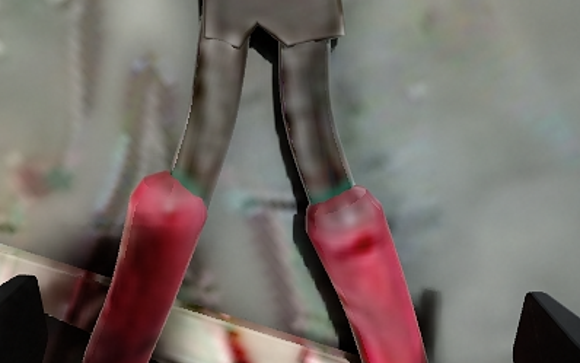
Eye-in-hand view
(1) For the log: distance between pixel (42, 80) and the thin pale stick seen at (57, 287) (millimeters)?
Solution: 45 millimetres
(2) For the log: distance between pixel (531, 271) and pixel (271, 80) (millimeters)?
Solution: 69 millimetres
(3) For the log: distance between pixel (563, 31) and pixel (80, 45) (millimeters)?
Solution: 95 millimetres
